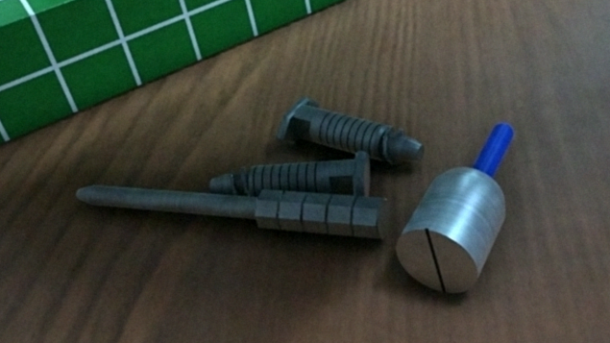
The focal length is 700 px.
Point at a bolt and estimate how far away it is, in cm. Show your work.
Location: (375, 134)
Opposite edges: (282, 116), (424, 151)
Span in the image = sqrt((424 - 282)^2 + (151 - 116)^2) = 146 px
Physical span ≈ 4.7 cm
Depth = focal length * physical span / span in the image = 700 * 4.7 / 146 = 22.5 cm
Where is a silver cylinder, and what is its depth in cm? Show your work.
Location: (443, 250)
Opposite edges: (428, 187), (503, 221)
Span in the image = sqrt((503 - 428)^2 + (221 - 187)^2) = 82 px
Physical span ≈ 2.0 cm
Depth = focal length * physical span / span in the image = 700 * 2.0 / 82 = 17.1 cm
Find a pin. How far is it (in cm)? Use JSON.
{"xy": [354, 214], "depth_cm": 18.0}
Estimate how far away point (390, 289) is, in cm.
17.2
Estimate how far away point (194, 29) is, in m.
0.276
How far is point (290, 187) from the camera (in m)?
0.197
